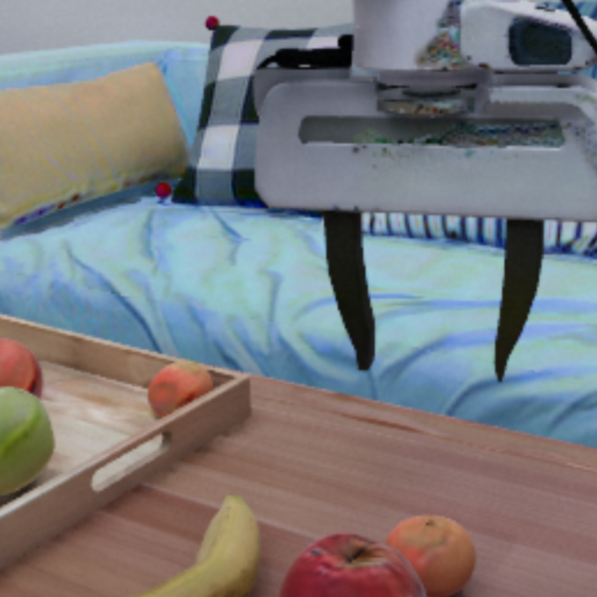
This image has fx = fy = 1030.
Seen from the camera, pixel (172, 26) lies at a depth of 2.37m.
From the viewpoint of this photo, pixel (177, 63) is 1.99m away.
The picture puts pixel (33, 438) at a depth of 0.74m.
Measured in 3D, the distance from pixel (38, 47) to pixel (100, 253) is 1.01m.
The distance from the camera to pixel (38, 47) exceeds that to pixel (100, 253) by 0.82m.
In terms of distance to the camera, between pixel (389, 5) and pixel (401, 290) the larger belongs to pixel (401, 290).
